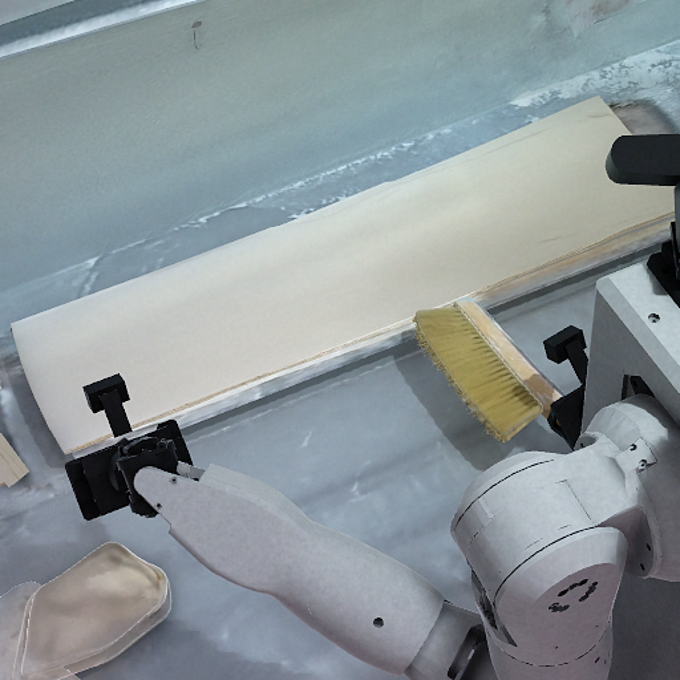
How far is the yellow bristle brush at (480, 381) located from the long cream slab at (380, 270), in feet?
The direct distance between the yellow bristle brush at (480, 381) and the long cream slab at (380, 270) works out to 0.9 feet.

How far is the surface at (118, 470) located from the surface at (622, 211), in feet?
The direct distance between the surface at (118, 470) and the surface at (622, 211) works out to 2.9 feet.

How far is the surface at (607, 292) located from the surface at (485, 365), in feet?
The direct distance between the surface at (607, 292) and the surface at (485, 365) works out to 2.5 feet.

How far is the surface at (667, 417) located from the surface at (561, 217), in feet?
The direct distance between the surface at (667, 417) and the surface at (561, 217) works out to 3.4 feet.

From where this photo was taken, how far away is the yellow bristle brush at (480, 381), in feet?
Looking through the camera, the yellow bristle brush at (480, 381) is about 7.4 feet away.

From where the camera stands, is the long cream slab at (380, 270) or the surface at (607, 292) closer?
Between the surface at (607, 292) and the long cream slab at (380, 270), the nearer to the camera turns out to be the surface at (607, 292).

